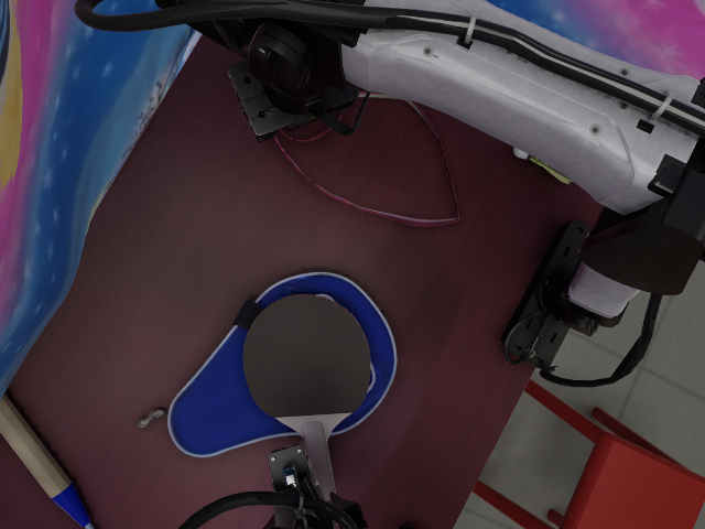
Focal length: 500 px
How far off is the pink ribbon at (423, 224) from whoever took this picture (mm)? 662 mm
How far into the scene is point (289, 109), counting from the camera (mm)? 426 mm
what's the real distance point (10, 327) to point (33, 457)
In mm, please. 251 mm
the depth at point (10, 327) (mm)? 410 mm
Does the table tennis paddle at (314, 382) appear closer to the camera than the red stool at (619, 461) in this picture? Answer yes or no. yes
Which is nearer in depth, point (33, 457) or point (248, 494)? point (248, 494)
